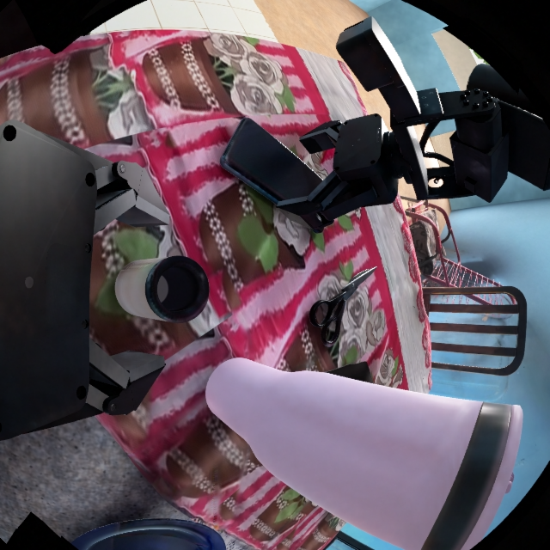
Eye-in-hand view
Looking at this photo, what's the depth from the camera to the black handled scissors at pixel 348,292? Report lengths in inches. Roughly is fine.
~15 in

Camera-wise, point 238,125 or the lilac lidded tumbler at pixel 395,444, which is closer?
The lilac lidded tumbler at pixel 395,444

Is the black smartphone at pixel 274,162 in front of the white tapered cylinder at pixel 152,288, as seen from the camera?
Nope

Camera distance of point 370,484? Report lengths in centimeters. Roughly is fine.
~8 cm

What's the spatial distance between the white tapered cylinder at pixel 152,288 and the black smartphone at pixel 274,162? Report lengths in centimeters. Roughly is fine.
~23 cm

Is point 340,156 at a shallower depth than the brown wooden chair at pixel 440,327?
Yep

